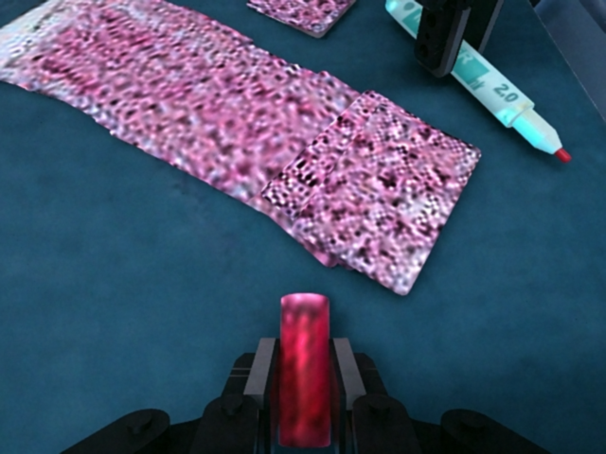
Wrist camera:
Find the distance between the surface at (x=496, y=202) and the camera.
Approx. 17.4 centimetres
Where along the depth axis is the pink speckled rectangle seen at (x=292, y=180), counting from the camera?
Approx. 17.2 centimetres
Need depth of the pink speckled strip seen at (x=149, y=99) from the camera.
Approx. 19.6 centimetres
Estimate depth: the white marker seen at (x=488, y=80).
Approx. 18.2 centimetres
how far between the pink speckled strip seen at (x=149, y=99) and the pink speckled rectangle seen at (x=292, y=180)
Approx. 9.4 centimetres
